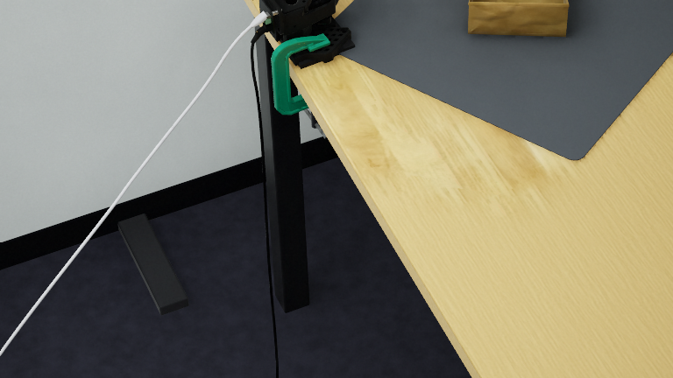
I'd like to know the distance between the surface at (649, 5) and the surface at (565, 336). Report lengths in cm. Around 57 centimetres.
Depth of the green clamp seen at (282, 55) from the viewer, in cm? Around 237 centimetres.
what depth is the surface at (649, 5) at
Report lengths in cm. Around 244 centimetres.
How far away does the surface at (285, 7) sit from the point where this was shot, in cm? Around 235 centimetres.
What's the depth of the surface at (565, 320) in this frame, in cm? Around 209 centimetres.
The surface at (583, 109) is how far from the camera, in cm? Around 231 centimetres.
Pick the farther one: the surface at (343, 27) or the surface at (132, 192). The surface at (132, 192).
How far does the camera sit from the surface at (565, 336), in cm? Around 207 centimetres.
